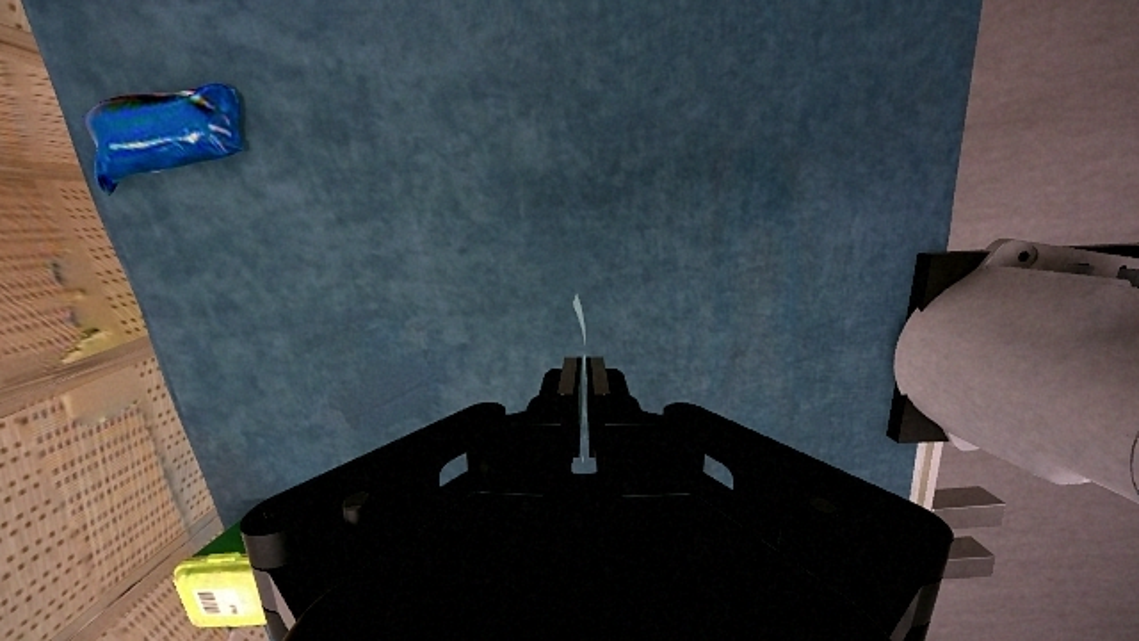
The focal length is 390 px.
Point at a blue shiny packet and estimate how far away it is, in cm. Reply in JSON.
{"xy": [132, 127], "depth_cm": 29.3}
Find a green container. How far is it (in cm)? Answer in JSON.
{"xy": [228, 545], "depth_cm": 36.3}
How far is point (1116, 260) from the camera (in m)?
0.309
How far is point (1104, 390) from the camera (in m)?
0.218
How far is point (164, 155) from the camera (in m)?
0.304
